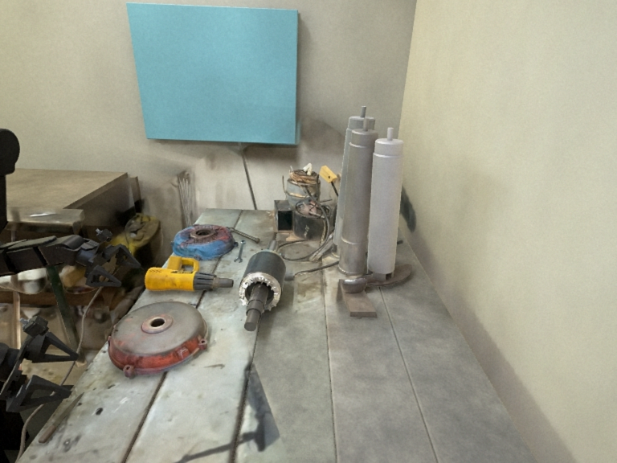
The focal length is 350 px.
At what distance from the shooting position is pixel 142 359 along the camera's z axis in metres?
0.791

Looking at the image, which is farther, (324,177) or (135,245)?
(135,245)

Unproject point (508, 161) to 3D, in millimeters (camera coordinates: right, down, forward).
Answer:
(563, -196, 991)

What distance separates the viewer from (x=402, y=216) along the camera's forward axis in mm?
2031

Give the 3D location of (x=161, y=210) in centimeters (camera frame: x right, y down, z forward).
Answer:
(-98.8, -14.3, 237.0)

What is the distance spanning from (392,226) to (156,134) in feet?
5.459

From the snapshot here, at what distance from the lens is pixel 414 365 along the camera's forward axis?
862 millimetres

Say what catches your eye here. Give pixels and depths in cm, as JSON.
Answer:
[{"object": "tall light-grey cylinder", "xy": [386, 223], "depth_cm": 107.7}, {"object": "motor rotor", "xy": [269, 286], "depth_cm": 101.7}]

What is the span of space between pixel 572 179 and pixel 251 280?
2.619 feet

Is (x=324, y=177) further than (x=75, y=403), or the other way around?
(x=324, y=177)

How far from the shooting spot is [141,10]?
72.92 inches

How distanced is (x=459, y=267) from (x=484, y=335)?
26.7 cm

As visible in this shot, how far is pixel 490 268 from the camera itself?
1066 millimetres

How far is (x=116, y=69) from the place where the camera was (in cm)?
201.4

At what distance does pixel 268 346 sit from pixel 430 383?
397 mm

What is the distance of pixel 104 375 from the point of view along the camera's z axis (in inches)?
31.45

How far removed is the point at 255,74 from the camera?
198.1 cm

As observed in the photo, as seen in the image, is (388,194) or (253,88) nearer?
(388,194)
